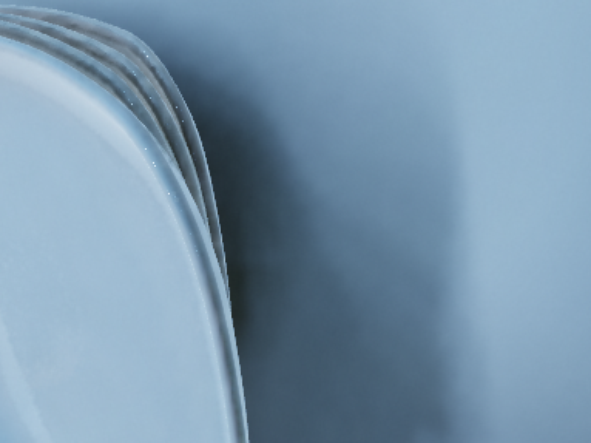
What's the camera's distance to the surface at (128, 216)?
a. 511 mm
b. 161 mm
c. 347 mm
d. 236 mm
b
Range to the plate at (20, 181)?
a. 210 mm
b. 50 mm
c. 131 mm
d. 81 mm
a
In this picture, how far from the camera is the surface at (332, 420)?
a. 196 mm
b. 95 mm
a
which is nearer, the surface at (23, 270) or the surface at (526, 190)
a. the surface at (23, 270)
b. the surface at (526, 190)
b
